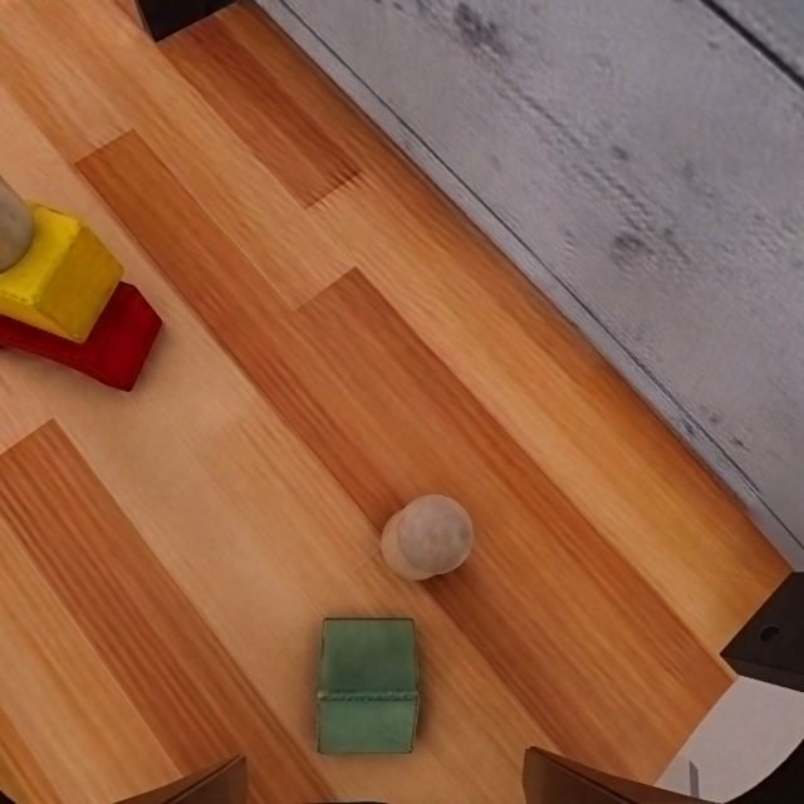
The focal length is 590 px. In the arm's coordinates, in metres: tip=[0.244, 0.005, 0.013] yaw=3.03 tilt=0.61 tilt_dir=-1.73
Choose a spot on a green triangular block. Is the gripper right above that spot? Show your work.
Green triangular block: pixel (381, 715)
Spot straight below the gripper: (381, 727)
Error right in the picture ≈ 0.000 m
Error up in the picture ≈ 0.004 m
Picture right, in the arm's axes = (cos(yaw), sin(yaw)) = (cos(3.03), sin(3.03)) = (-0.994, 0.111)
Picture up, in the arm's axes = (-sin(yaw), cos(yaw)) = (-0.111, -0.994)
Move = error right · picture right + error up · picture up = 0.000 · (-0.994, 0.111) + 0.004 · (-0.111, -0.994) = (0.000, -0.004) m
Target = tip + move = (0.244, 0.005) + (0.000, -0.004) = (0.244, 0.001) m
Length of the move = √(0.000² + (-0.004)²) = 0.004 m
Lined up (within 0.02 m)? 0.004 < 0.02, so yes
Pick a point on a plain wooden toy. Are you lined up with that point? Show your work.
Plain wooden toy: pixel (422, 528)
Spot straight below the gripper: (381, 727)
Error right in the picture ≈ 0.009 m
Error up in the picture ≈ 0.055 m
Picture right, in the arm's axes = (cos(yaw), sin(yaw)) = (cos(3.03), sin(3.03)) = (-0.994, 0.111)
Picture up, in the arm's axes = (-sin(yaw), cos(yaw)) = (-0.111, -0.994)
Move = error right · picture right + error up · picture up = 0.009 · (-0.994, 0.111) + 0.055 · (-0.111, -0.994) = (-0.015, -0.054) m
Target = tip + move = (0.244, 0.005) + (-0.015, -0.054) = (0.229, -0.049) m
Length of the move = √((-0.015)² + (-0.054)²) = 0.056 m
Lined up (within 0.02 m)? 0.056 ≥ 0.02, so no
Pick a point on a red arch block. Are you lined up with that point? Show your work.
Red arch block: pixel (133, 322)
Spot straight below the gripper: (381, 727)
Error right in the picture ≈ -0.082 m
Error up in the picture ≈ 0.126 m
Picture right, in the arm's axes = (cos(yaw), sin(yaw)) = (cos(3.03), sin(3.03)) = (-0.994, 0.111)
Picture up, in the arm's axes = (-sin(yaw), cos(yaw)) = (-0.111, -0.994)
Move = error right · picture right + error up · picture up = -0.082 · (-0.994, 0.111) + 0.126 · (-0.111, -0.994) = (0.068, -0.134) m
Target = tip + move = (0.244, 0.005) + (0.068, -0.134) = (0.312, -0.129) m
Length of the move = √(0.068² + (-0.134)²) = 0.150 m
Lined up (within 0.02 m)? 0.150 ≥ 0.02, so no
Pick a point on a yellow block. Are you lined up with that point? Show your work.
Yellow block: pixel (67, 248)
Spot straight below the gripper: (381, 727)
Error right in the picture ≈ -0.087 m
Error up in the picture ≈ 0.131 m
Picture right, in the arm's axes = (cos(yaw), sin(yaw)) = (cos(3.03), sin(3.03)) = (-0.994, 0.111)
Picture up, in the arm's axes = (-sin(yaw), cos(yaw)) = (-0.111, -0.994)
Move = error right · picture right + error up · picture up = -0.087 · (-0.994, 0.111) + 0.131 · (-0.111, -0.994) = (0.072, -0.140) m
Target = tip + move = (0.244, 0.005) + (0.072, -0.140) = (0.316, -0.135) m
Length of the move = √(0.072² + (-0.140)²) = 0.157 m
Lined up (within 0.02 m)? 0.157 ≥ 0.02, so no
